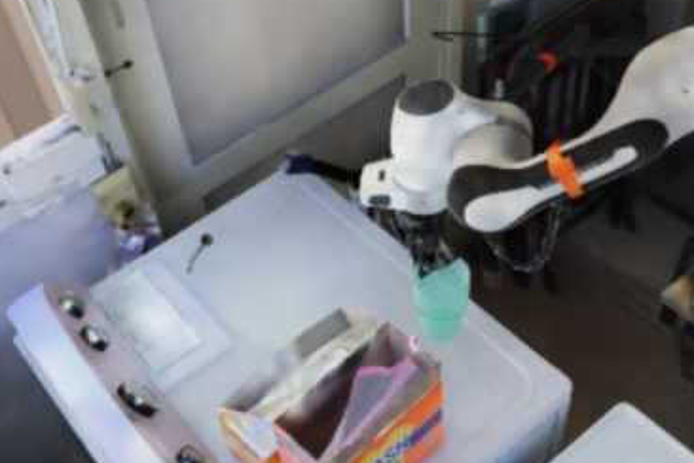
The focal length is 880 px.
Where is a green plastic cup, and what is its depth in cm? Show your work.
Location: (448, 285)
Edges: (413, 299), (467, 299)
Size in pixels = 467 − 413 = 54 px
Real size ≈ 8.0 cm
Distance from the camera = focal length × real size ÷ size in pixels = 880 × 8.0 ÷ 54 = 130.4 cm
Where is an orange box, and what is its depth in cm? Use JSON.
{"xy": [304, 397], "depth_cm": 118.7}
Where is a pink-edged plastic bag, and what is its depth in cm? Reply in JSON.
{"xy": [368, 399], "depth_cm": 124.0}
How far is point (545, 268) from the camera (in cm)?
257.1
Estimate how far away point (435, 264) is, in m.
1.292
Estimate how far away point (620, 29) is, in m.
2.163
